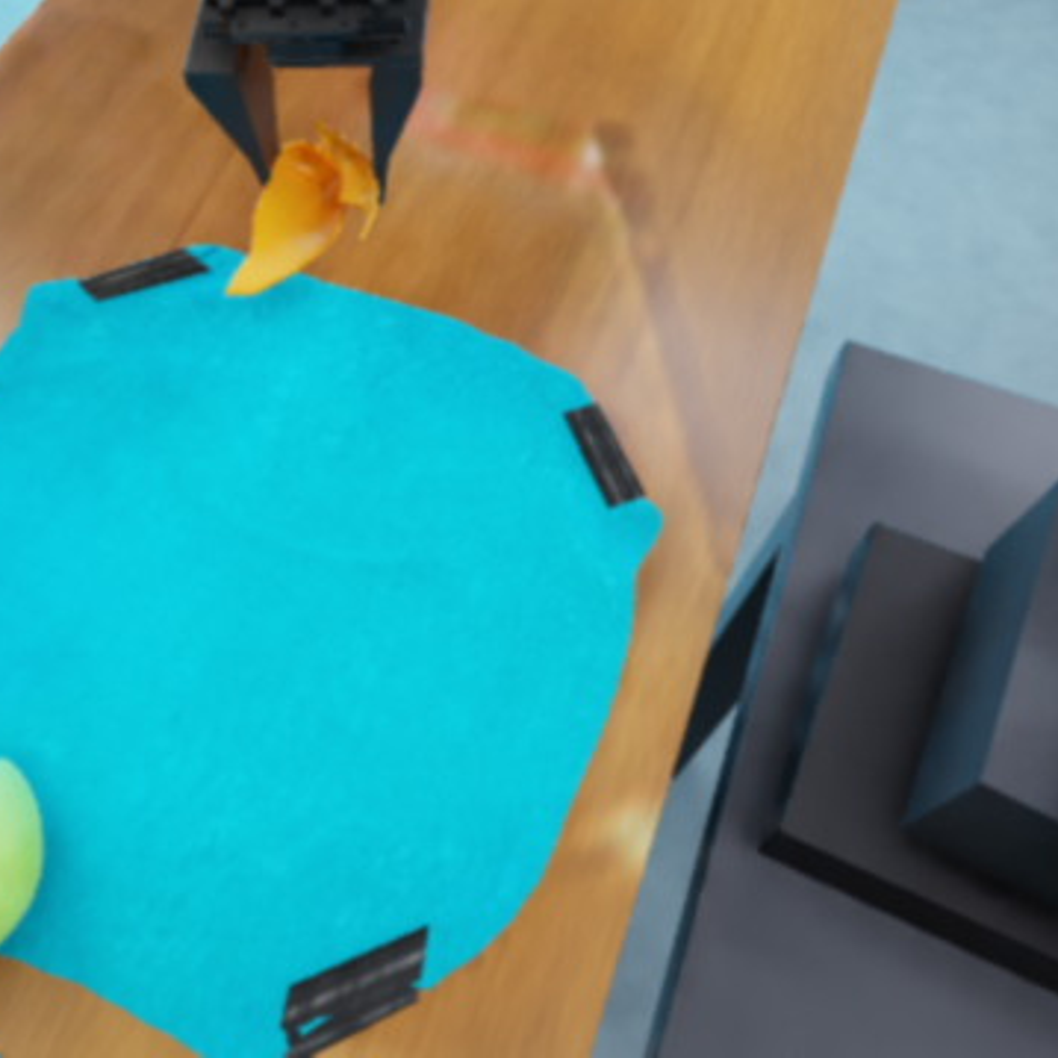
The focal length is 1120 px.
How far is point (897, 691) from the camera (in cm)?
48.1
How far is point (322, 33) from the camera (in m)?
0.428
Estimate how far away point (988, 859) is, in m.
0.427
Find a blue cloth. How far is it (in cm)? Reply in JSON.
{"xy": [257, 520], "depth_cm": 47.8}
